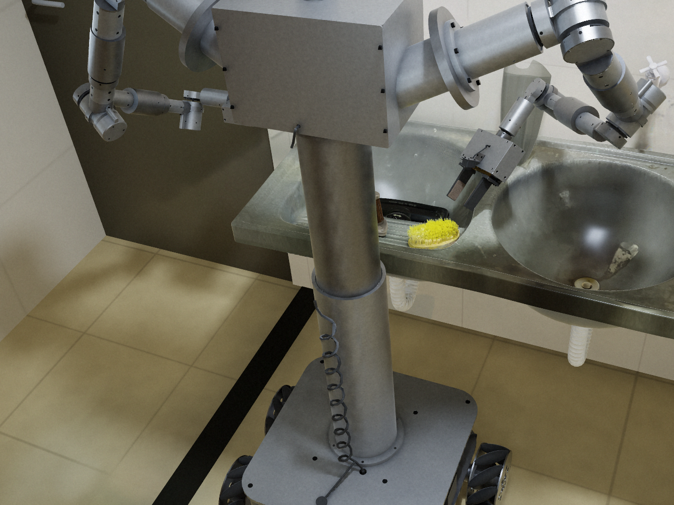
### How far does the camera sit from the sink basin at column 601, row 204 (meters)?
2.03 metres

### How far does the camera sit from the spot at pixel column 50, row 494 (meters)?
2.34 metres

### How far does the camera sit from the spot at pixel column 533, row 179 (meters)?
2.02 metres

